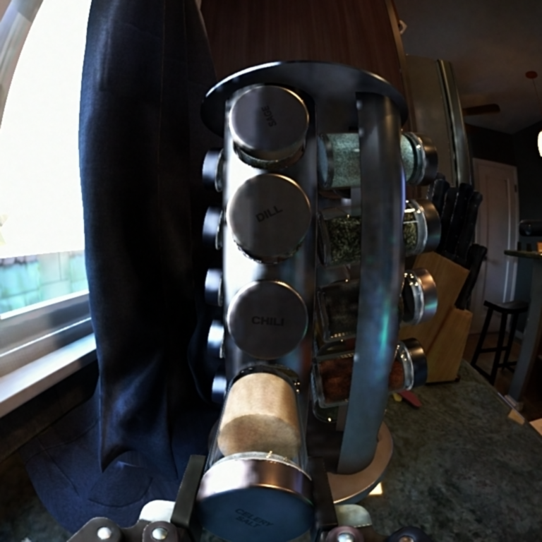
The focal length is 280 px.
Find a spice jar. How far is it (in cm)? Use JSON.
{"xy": [260, 215], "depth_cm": 14.0}
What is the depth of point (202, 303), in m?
0.379
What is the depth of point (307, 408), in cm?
21.1
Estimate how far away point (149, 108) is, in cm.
26.0
